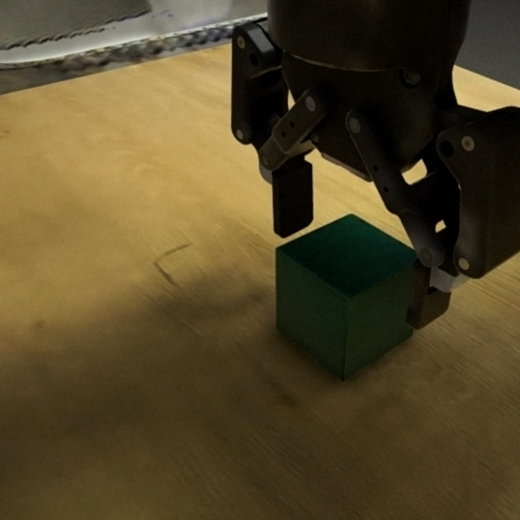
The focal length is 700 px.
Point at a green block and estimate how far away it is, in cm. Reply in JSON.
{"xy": [321, 282], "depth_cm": 30.6}
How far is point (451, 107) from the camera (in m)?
0.252
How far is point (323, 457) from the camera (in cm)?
29.1
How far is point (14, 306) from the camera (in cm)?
36.2
